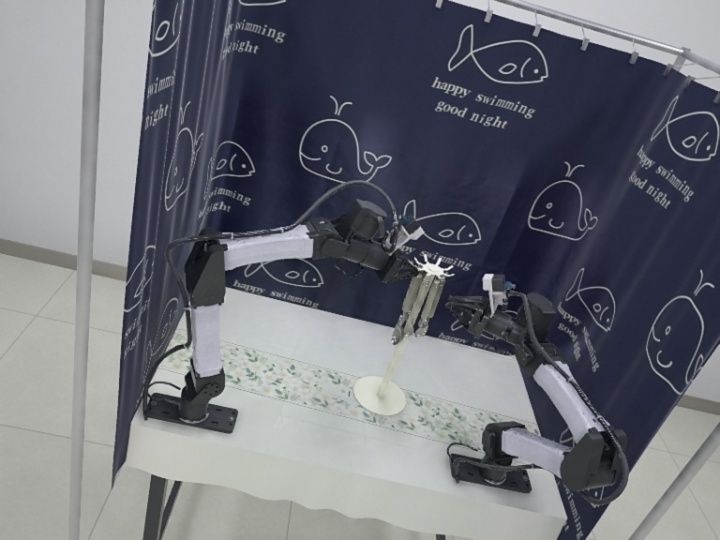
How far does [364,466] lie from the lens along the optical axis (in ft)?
4.562

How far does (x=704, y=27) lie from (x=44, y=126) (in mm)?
2712

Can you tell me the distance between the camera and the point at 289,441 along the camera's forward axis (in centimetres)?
139.6

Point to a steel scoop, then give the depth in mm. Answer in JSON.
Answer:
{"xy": [416, 281], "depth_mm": 1401}

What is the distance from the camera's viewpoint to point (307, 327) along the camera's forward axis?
1.780 meters

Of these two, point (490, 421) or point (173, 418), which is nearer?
point (173, 418)

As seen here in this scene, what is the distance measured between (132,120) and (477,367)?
177.4cm

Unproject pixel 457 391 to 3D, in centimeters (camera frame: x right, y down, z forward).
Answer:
(27.4, 34.3, 171.1)

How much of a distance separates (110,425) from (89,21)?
1793 mm

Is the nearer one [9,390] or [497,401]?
[497,401]

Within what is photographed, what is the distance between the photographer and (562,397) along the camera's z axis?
4.022 ft

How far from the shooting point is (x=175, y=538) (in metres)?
1.918

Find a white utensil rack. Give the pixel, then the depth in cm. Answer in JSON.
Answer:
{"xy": [377, 391], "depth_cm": 161.7}

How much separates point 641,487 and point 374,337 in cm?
166.3

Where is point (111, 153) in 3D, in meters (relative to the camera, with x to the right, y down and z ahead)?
(-1.086, -0.509, 2.642)

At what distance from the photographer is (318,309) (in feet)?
6.141

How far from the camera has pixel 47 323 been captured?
101.45 inches

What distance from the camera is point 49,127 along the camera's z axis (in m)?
2.590

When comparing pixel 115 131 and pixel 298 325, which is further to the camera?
pixel 115 131
